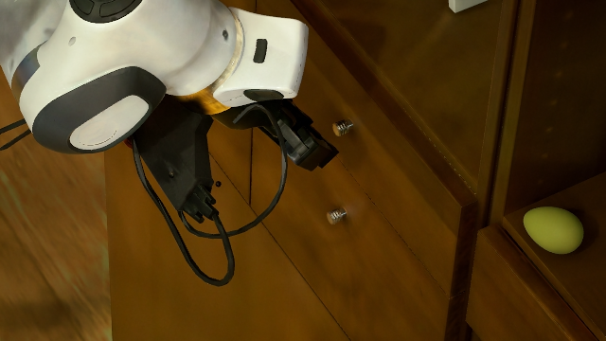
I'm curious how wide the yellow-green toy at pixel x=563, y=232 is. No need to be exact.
5 cm
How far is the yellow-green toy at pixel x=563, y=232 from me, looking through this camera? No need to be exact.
183 cm
